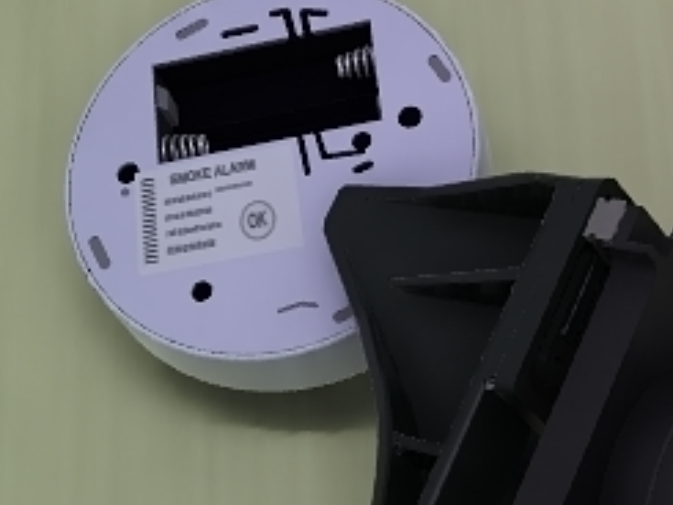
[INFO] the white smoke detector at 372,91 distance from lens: 49.4 cm
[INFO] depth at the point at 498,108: 54.1 cm
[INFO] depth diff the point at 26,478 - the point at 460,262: 7.1 cm
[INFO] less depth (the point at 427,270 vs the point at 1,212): The point at 427,270
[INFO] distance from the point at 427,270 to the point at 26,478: 12.9 cm
